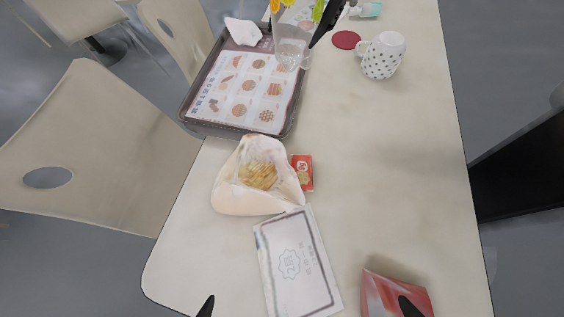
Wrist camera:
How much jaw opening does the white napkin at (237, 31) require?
About 10 centimetres
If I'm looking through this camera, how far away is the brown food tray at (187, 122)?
About 45 centimetres
